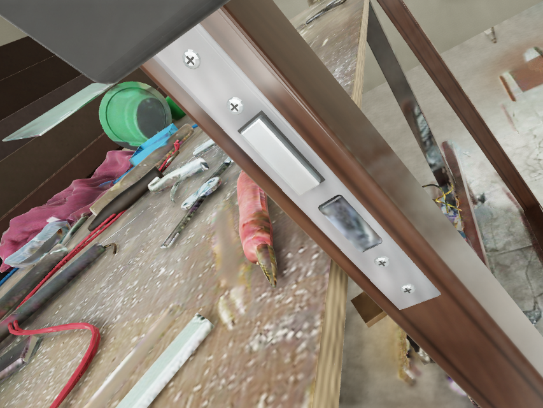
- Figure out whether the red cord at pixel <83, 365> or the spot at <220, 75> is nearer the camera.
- That would be the spot at <220, 75>.
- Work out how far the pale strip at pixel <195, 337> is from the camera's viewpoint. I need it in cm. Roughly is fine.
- That's 19 cm.
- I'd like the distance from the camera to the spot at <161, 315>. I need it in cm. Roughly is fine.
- Around 24 cm.
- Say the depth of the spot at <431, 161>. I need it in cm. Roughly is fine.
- About 128 cm.
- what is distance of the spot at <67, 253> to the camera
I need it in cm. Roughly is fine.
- 51 cm or so.
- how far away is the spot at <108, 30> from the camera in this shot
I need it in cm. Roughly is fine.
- It's 4 cm away.
